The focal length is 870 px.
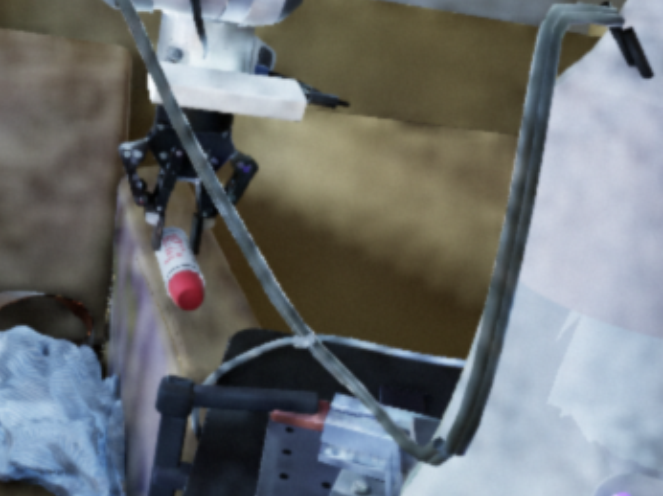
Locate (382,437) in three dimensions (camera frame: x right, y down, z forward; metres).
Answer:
(0.030, 0.113, 0.534)

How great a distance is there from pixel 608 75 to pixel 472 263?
132.4cm

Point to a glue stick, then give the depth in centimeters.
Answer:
[190, 292], 76.8 centimeters

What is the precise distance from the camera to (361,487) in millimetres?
518

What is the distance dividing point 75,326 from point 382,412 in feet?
3.219

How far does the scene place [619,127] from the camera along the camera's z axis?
0.342 meters

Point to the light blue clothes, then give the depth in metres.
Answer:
(12, 414), 0.929 metres

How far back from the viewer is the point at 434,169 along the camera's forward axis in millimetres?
1580

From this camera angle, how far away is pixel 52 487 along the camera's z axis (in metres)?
0.923

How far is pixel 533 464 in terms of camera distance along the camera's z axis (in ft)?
1.246

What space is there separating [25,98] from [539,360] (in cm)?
99.2

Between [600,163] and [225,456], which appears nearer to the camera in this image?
[600,163]

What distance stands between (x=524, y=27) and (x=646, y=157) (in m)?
1.203

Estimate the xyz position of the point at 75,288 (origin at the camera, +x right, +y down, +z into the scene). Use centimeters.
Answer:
(-36.5, 5.8, 122.9)

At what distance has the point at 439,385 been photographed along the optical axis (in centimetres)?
71.2

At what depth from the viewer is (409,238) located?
63.81 inches

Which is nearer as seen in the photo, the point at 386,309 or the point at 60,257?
the point at 60,257

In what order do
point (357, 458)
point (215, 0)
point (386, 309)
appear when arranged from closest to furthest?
1. point (357, 458)
2. point (215, 0)
3. point (386, 309)

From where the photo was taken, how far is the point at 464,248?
165.6 centimetres
